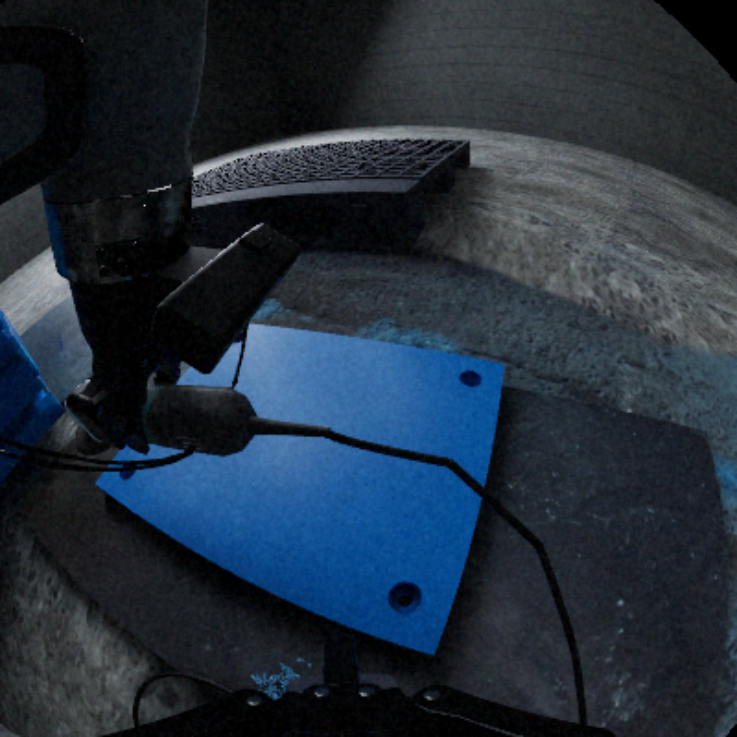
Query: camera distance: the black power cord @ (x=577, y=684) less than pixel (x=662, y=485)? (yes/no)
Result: Yes.
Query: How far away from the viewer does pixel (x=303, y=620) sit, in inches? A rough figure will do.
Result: ~11 in.
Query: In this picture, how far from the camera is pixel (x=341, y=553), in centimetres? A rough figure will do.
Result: ~30 cm.
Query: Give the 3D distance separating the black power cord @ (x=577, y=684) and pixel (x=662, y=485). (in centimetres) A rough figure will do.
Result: ~28 cm.
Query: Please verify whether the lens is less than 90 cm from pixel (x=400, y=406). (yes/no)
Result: Yes.
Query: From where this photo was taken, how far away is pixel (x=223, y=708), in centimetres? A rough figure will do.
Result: ~6 cm.
